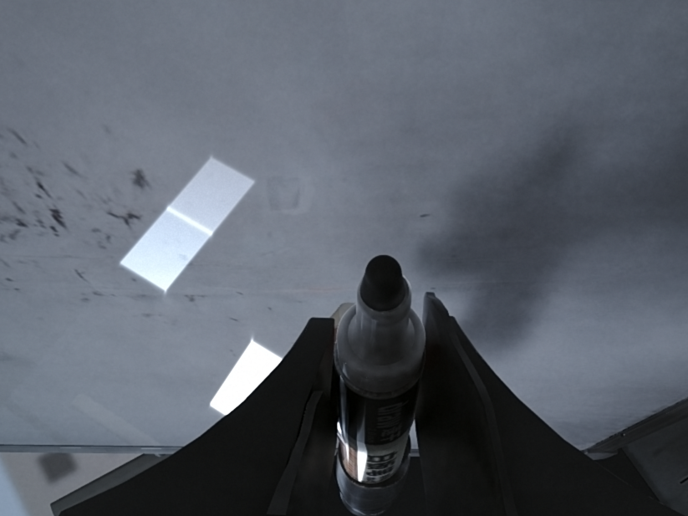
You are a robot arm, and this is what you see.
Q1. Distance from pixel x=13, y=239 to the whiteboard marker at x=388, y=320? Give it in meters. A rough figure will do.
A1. The distance is about 0.13 meters.

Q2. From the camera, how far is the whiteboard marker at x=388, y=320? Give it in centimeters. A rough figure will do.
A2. Its depth is about 8 centimeters.

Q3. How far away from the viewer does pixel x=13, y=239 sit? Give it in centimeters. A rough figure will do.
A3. The depth is 17 centimeters.

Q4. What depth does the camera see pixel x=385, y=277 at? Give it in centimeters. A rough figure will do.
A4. I'd estimate 8 centimeters.

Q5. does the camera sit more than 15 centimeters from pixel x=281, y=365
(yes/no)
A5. No.

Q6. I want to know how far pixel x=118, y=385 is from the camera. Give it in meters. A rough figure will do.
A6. I'd estimate 0.30 meters.

